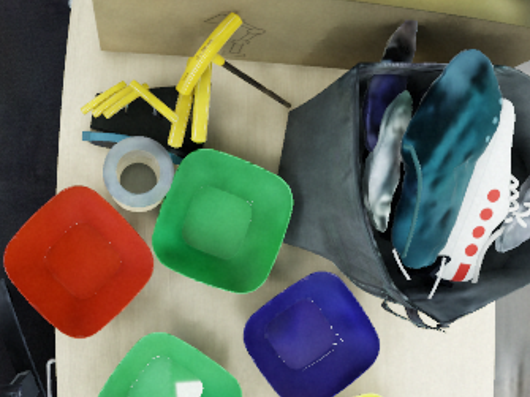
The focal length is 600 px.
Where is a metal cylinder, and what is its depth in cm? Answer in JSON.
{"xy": [117, 154], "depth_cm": 81.8}
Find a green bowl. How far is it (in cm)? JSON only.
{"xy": [176, 378], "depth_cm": 92.5}
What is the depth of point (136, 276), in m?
0.90
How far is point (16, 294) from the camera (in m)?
1.65
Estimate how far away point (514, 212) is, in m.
0.85
